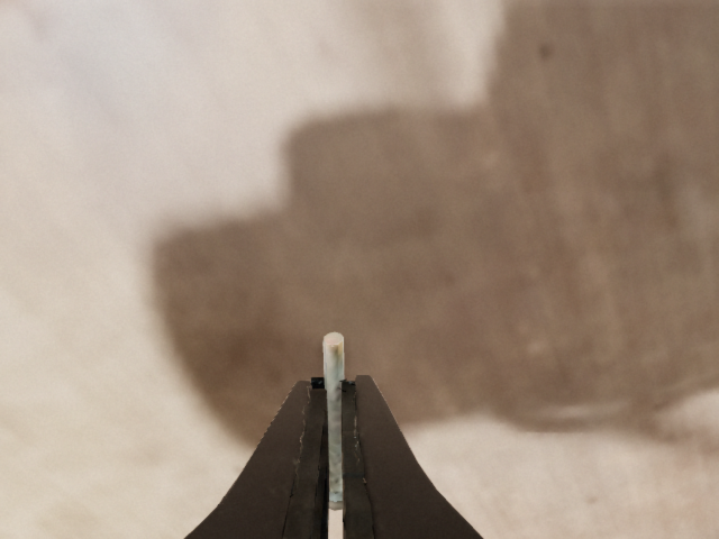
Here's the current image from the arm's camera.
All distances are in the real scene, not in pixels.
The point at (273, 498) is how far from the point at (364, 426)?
The direct distance between the point at (364, 426) and the point at (273, 498) works out to 0.7 inches.
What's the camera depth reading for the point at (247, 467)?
The estimated depth of the point at (247, 467) from the camera is 2.6 inches.
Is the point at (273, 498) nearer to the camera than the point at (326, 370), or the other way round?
Of the point at (326, 370) and the point at (273, 498), the shallower in depth is the point at (273, 498).
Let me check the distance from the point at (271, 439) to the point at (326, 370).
A straight line from the point at (271, 439) to the point at (326, 370) would be 0.7 inches long.
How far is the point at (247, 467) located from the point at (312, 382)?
The distance from the point at (247, 467) to the point at (312, 382) is 1.1 inches.
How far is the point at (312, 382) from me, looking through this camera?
Along the camera's viewing axis, the point at (312, 382) is 3.7 inches out.
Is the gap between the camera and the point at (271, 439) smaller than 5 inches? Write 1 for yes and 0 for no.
1
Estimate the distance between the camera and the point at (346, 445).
The z-distance from the camera to the point at (346, 445) is 2.8 inches.
